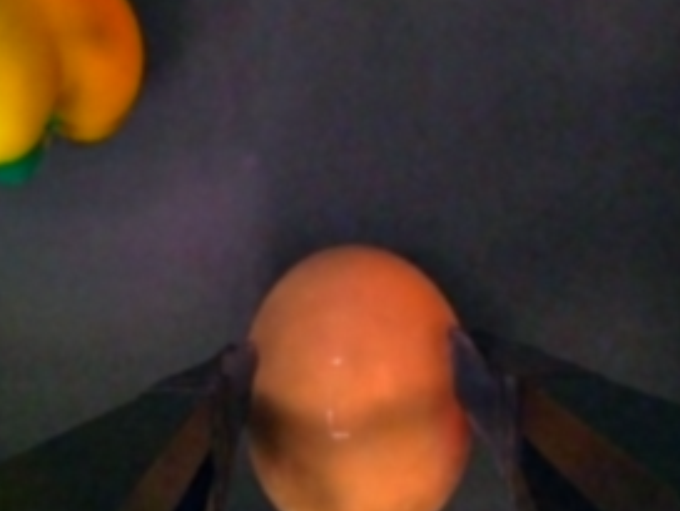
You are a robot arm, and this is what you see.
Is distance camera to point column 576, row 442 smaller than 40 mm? no
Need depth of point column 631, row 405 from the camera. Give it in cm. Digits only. 10.1
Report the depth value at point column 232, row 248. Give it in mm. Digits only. 151
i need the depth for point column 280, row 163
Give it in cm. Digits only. 14.3
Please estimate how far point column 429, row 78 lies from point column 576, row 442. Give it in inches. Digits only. 2.8
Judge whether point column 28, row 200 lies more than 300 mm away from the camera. no
